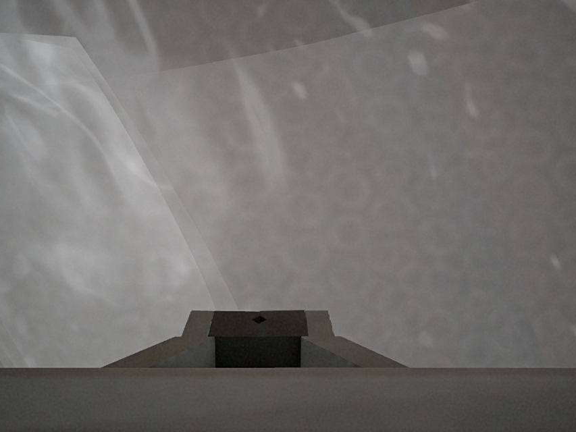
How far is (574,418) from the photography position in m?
0.074

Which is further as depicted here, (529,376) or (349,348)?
(349,348)

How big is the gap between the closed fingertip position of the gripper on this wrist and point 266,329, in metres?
0.018

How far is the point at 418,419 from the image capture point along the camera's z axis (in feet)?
0.243

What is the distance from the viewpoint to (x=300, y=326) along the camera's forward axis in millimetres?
126

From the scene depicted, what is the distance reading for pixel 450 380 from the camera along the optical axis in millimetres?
83

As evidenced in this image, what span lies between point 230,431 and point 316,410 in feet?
0.035

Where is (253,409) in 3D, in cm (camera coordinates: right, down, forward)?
(-0.4, 2.3, 7.6)

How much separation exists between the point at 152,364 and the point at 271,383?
0.032 meters

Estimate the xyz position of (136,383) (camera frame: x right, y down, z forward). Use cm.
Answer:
(-1.9, 2.1, 8.2)

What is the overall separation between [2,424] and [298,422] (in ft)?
0.109

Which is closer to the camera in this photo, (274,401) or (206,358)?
(274,401)

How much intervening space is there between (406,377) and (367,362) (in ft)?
0.080

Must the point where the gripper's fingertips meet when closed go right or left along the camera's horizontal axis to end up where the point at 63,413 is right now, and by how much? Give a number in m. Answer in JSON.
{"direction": "left", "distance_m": 0.020}

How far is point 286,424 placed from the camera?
0.239 feet

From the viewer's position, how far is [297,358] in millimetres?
122

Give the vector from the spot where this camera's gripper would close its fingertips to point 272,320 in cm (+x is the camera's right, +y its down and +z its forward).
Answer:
(0.3, -0.6, -1.2)

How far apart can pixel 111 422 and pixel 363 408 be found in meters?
0.029

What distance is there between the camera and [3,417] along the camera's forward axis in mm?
74

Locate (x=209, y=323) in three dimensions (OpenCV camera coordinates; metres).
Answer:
(-0.015, 0.021, 0.127)

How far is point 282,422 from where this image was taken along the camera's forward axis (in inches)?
2.88

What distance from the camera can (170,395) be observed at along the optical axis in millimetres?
79

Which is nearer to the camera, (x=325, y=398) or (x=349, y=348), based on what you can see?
(x=325, y=398)

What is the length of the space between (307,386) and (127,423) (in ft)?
0.073
